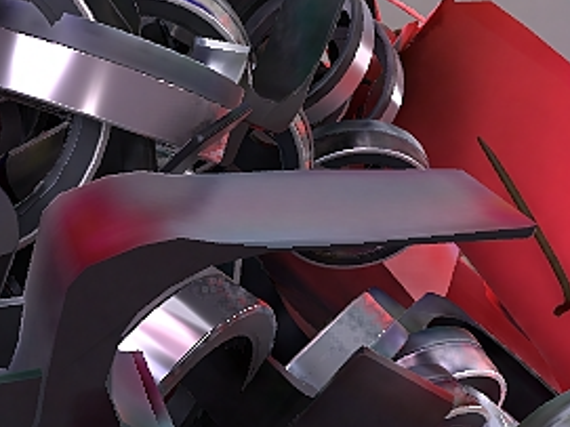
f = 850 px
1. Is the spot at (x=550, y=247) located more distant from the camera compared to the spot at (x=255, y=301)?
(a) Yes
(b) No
a
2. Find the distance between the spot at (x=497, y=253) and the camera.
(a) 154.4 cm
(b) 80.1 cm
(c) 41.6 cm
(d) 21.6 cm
c
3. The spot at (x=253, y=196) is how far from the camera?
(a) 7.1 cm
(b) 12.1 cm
b
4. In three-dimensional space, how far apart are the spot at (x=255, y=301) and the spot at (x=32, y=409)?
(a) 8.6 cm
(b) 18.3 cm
a
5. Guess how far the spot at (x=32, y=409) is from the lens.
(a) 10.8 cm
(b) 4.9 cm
a
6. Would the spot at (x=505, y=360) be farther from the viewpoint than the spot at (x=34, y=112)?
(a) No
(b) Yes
b
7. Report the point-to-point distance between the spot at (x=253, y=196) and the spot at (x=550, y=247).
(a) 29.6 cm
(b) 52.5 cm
a
